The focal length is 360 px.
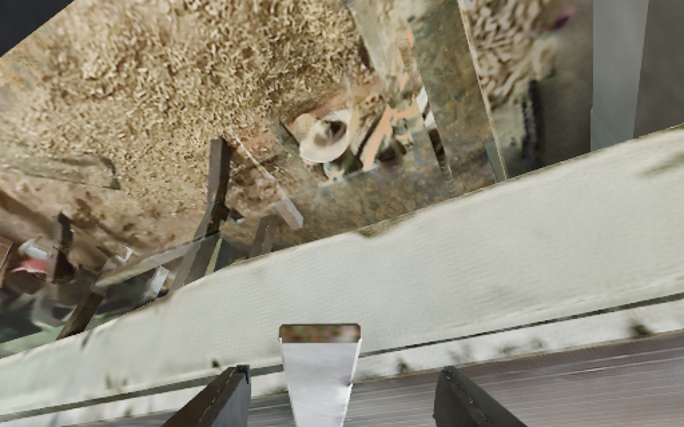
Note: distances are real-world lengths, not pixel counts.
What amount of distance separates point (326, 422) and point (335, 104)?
83.0 centimetres

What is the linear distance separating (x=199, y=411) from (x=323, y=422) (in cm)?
9.7

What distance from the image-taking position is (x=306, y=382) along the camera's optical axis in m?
0.11

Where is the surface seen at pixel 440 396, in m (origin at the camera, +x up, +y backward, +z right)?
(-0.043, -0.085, 0.023)

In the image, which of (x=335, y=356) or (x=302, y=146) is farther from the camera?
(x=302, y=146)

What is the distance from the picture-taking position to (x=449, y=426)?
0.08 meters

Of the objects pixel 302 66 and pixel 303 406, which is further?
pixel 302 66

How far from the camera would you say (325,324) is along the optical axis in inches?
3.53

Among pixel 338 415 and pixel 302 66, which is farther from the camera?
pixel 302 66

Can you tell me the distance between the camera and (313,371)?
102 mm

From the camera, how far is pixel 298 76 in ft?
3.31

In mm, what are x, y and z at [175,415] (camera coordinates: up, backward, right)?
(-37, -66, -30)

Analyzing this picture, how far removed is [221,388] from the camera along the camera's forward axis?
7.7cm

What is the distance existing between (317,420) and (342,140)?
2.629ft

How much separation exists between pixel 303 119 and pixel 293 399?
894mm

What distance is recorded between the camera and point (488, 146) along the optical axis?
1232mm

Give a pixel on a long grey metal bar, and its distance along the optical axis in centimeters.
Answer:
(325, 358), 9.5 centimeters

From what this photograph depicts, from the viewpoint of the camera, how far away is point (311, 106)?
0.86 m
